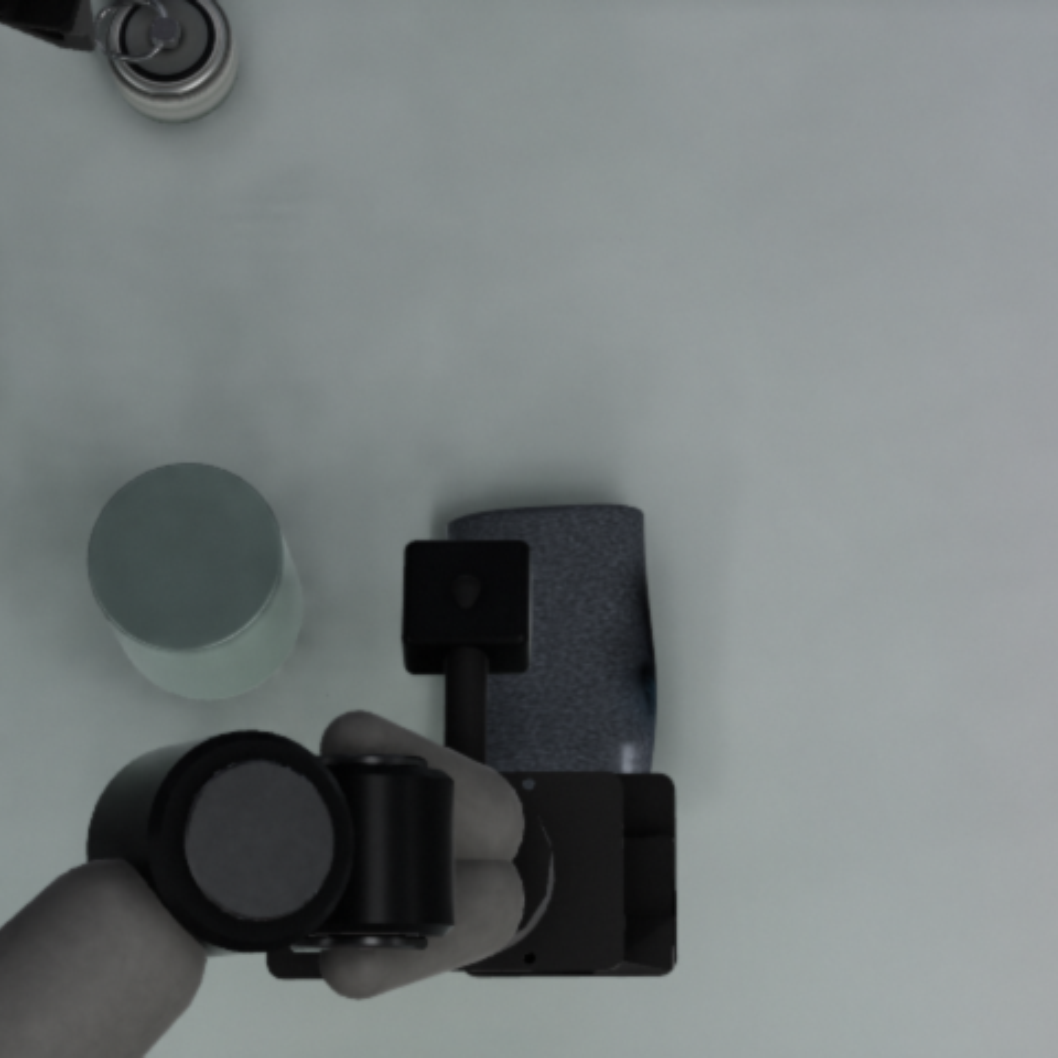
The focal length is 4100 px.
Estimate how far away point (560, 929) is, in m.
1.34
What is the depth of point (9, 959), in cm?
114.7
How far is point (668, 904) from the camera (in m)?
1.36
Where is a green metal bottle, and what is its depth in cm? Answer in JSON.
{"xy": [168, 578], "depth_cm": 148.7}
